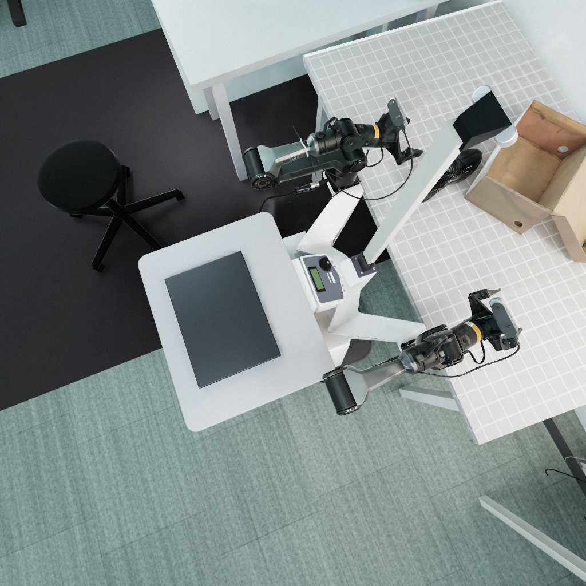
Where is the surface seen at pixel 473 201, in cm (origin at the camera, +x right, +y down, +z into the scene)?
(57.3, -29.2, 102.9)

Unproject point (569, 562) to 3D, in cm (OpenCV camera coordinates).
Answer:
(86.4, 84.4, 101.4)

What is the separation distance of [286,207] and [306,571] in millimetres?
1795

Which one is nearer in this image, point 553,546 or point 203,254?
point 203,254

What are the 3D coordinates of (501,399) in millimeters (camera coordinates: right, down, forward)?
(581, 298, 906)

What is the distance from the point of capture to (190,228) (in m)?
1.840

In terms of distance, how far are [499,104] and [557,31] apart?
1.137m

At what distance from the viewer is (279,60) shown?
121.7 cm

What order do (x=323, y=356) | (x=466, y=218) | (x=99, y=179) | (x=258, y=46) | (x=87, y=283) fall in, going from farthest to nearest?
(x=87, y=283)
(x=99, y=179)
(x=258, y=46)
(x=466, y=218)
(x=323, y=356)

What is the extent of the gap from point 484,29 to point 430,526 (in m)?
2.076

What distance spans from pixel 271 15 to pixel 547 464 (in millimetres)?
2300

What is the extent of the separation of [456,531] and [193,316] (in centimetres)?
157.2

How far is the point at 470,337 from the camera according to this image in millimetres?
723

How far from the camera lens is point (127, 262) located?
1797 mm

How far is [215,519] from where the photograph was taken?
150.7 centimetres

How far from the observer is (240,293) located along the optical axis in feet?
2.952

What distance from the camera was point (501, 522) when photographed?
1.493 meters

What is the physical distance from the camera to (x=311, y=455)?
5.139 ft

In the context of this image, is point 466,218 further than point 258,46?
No

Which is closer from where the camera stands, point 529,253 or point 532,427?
point 529,253

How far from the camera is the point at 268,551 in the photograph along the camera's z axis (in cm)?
147.5

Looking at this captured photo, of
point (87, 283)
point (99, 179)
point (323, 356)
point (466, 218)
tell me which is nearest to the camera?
point (323, 356)

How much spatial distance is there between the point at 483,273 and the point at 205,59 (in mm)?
1221
